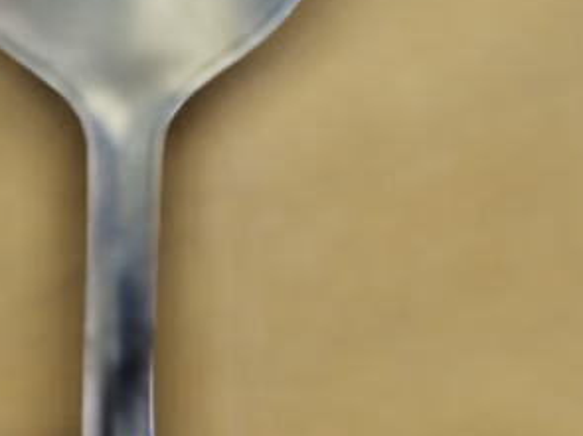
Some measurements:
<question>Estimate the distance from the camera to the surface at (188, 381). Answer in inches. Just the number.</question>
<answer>4.1</answer>
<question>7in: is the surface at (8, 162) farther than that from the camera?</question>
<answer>Nope.</answer>
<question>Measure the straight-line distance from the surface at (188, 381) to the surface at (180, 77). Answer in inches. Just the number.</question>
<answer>1.3</answer>
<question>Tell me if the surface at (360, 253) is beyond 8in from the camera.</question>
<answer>Nope.</answer>
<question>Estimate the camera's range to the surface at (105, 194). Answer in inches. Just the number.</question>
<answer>3.6</answer>
